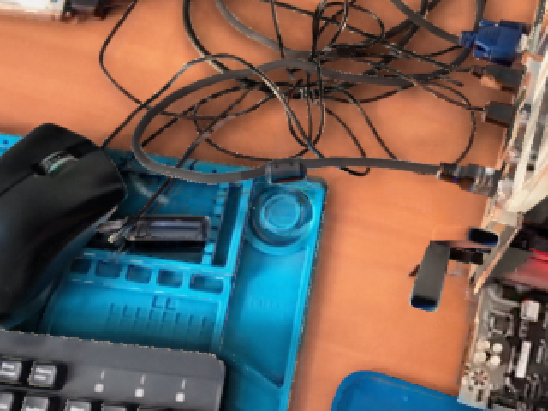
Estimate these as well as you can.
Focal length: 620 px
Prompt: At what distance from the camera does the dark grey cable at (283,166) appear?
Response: 35.5 centimetres from the camera.

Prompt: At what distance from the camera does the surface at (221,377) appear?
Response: 34.5 centimetres from the camera.

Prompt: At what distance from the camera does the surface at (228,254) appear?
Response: 37.8 centimetres from the camera.

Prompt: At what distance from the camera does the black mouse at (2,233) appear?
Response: 35.4 centimetres from the camera.

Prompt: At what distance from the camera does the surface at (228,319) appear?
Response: 37.1 centimetres from the camera.

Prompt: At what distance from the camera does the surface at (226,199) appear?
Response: 39.9 centimetres from the camera.

